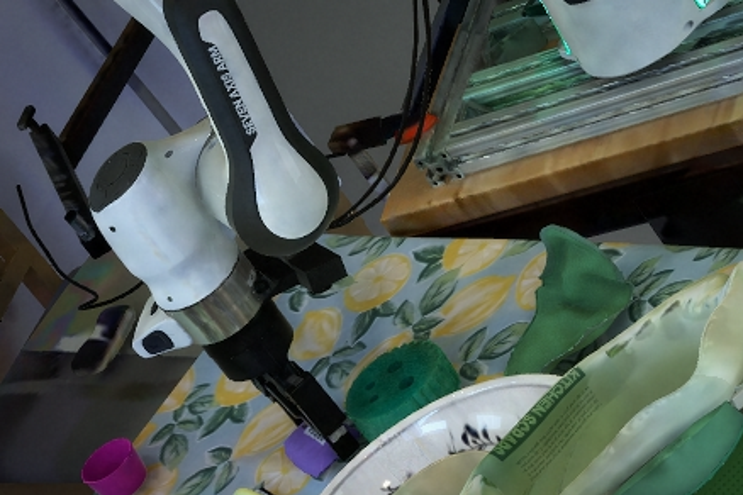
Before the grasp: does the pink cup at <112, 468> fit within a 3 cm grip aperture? No
